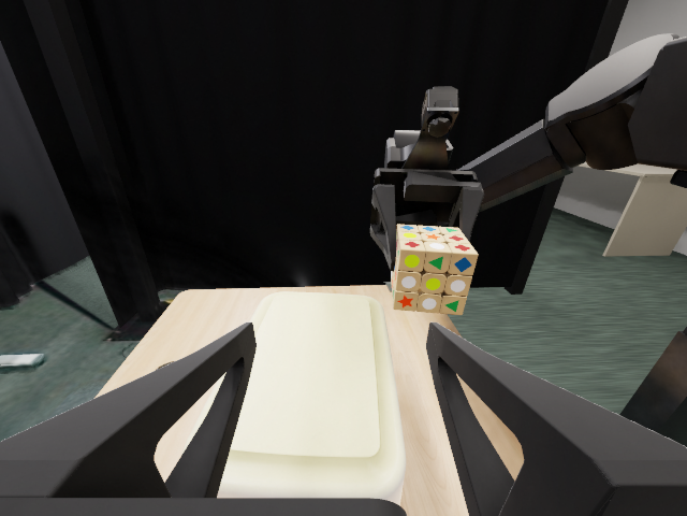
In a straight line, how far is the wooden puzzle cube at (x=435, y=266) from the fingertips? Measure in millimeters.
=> 117 mm in a straight line.
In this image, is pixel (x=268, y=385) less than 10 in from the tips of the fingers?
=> yes
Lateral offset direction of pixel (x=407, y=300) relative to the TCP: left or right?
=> My answer: right.
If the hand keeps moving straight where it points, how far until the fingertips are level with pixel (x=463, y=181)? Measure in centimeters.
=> 19.1 cm ahead.
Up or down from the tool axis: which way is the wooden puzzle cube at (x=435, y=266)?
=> Go down.
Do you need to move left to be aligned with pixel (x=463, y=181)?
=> no
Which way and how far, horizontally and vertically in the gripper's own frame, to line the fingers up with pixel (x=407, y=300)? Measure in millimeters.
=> To center pixel (x=407, y=300) on the tool axis, the gripper moves 53 mm to the right and 47 mm down.
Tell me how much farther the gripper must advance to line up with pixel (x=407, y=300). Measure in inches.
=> 3.8 in or so.
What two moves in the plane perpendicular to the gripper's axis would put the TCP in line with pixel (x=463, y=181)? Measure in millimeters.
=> Move 122 mm to the right and 32 mm up.
